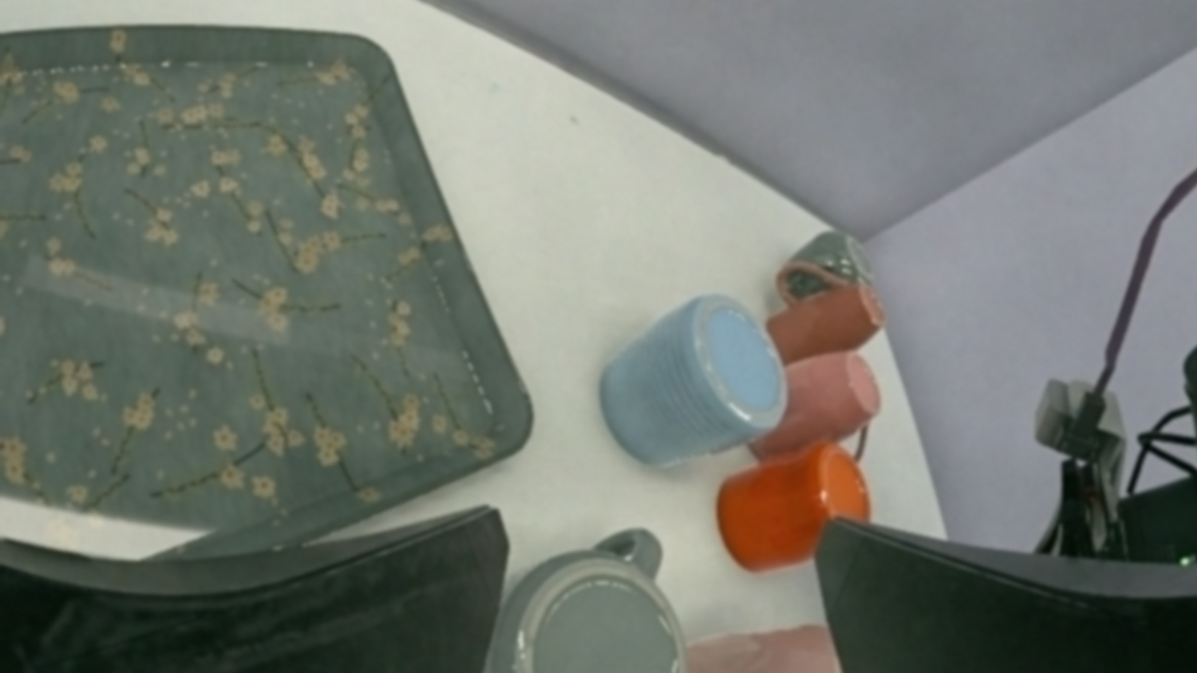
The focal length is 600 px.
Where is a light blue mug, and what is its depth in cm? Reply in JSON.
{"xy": [713, 375], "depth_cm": 33.9}
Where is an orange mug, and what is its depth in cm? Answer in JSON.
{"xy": [806, 483], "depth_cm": 38.1}
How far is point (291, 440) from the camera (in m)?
0.24
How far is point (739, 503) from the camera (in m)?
0.41
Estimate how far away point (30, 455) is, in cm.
14.0
